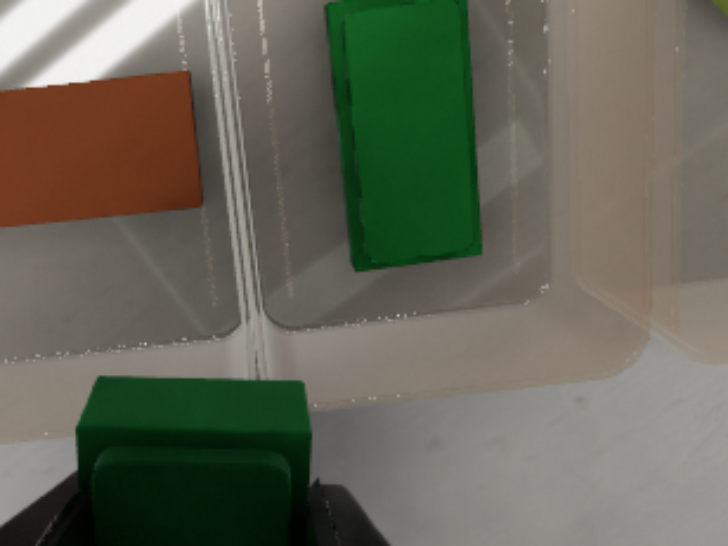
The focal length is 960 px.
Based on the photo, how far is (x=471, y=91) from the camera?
240mm

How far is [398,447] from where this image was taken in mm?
272

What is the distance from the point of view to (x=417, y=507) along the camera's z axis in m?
0.277

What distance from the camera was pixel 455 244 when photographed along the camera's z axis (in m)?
0.242

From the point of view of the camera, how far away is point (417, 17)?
0.230m

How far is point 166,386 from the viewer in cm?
13.9

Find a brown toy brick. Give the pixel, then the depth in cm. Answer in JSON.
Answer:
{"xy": [46, 135], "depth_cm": 22.5}

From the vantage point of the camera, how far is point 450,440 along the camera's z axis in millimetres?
274

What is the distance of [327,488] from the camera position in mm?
139
